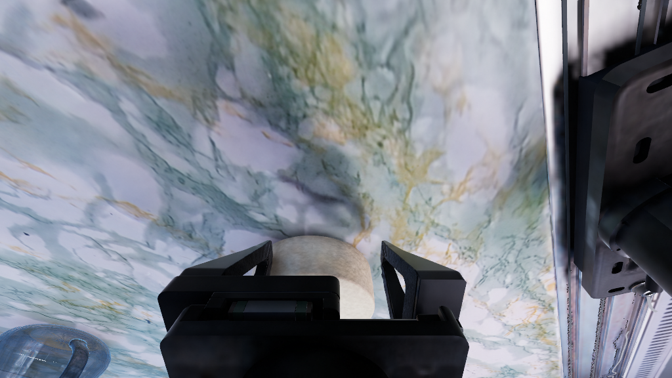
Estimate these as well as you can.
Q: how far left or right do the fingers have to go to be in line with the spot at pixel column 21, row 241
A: left 9.4 inches
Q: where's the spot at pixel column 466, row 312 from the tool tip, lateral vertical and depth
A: right 5.8 inches; down 4.6 inches; forward 2.3 inches
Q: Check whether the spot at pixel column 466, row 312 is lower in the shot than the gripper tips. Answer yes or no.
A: yes
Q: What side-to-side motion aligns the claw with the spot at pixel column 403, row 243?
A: right 2.4 inches
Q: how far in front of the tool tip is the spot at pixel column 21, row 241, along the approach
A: 0.6 inches
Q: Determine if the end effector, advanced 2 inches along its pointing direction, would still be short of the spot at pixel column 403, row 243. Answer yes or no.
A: no
